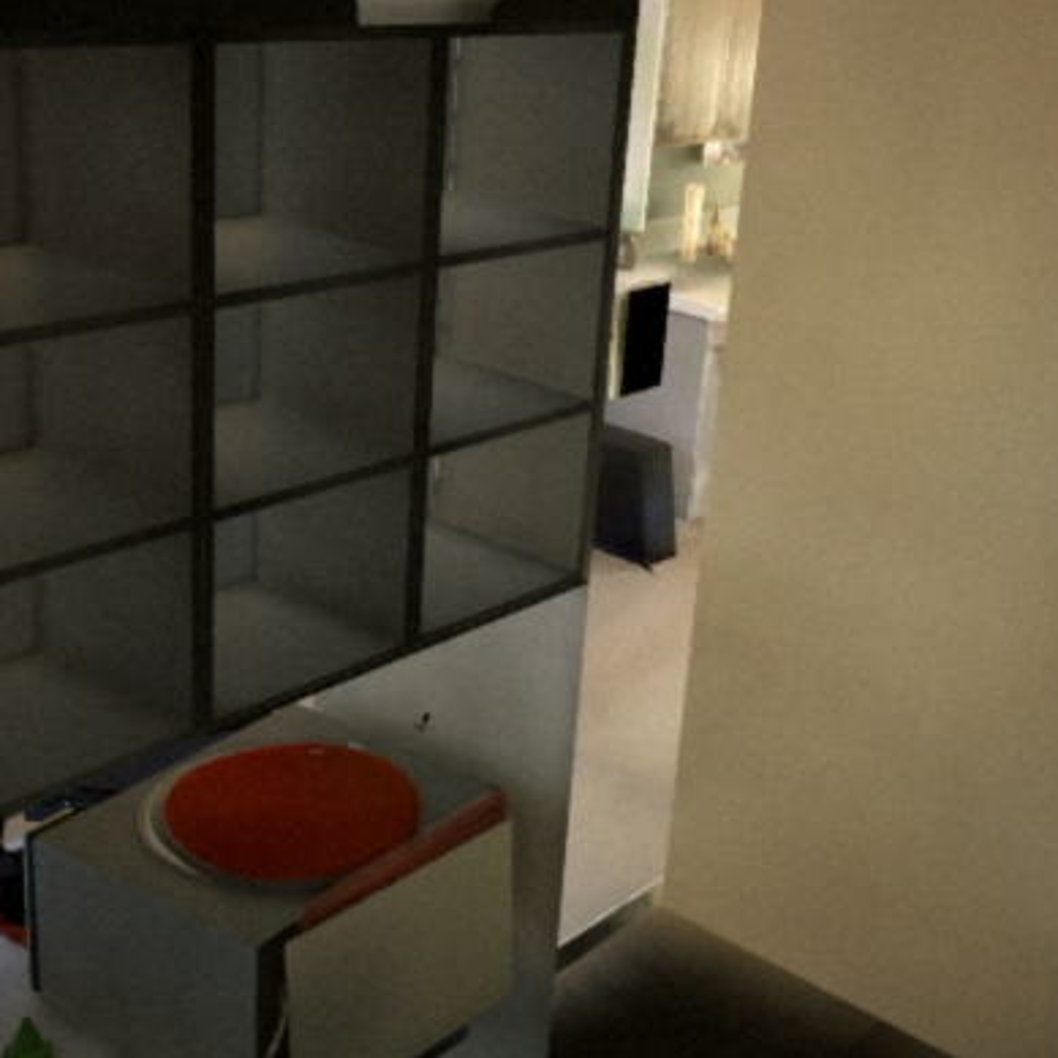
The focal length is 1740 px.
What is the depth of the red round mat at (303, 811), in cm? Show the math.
Physical span ≈ 37.7 cm
Opposite edges: (163, 811), (421, 811)
Span in the image = 421 - 163 = 258 px
Distance = focal length * physical span / span in the image = 1740 * 37.7 / 258 = 254.3 cm
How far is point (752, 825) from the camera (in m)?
4.07
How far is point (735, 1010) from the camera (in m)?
3.95
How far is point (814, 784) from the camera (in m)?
3.93
